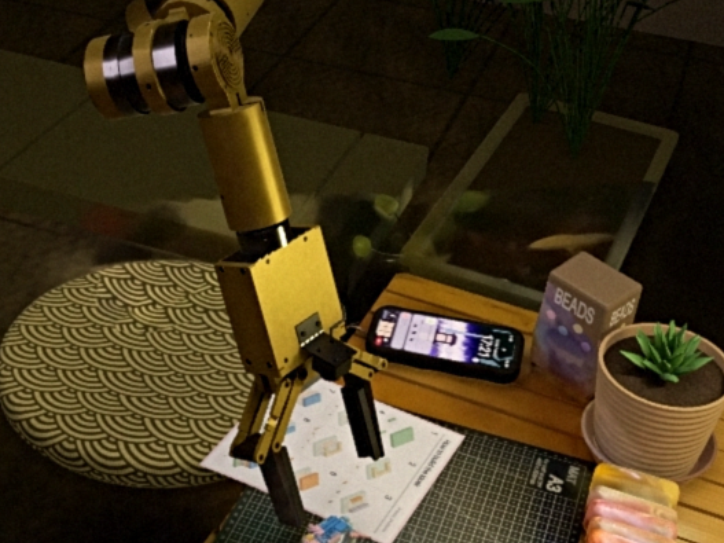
Prompt: Could you check which is nearer to the camera, the surface at column 252, row 403 or the printed box seen at column 570, row 319?
1) the printed box seen at column 570, row 319
2) the surface at column 252, row 403
Response: 2)

Prompt: Does the black cutting mat seen at column 498, row 516 appear deeper in the image than the black phone seen at column 414, row 338?
1) No
2) Yes
Response: 1)

Prompt: How far off is the ribbed pot seen at column 675, row 367 from whoever took this picture?
1) 21.1in
2) 45.3in
3) 97.3in
Response: 2)

Prompt: What distance separates the surface at column 407, row 309 from the camera?
1) 53.6in
2) 26.9in
Response: 1)

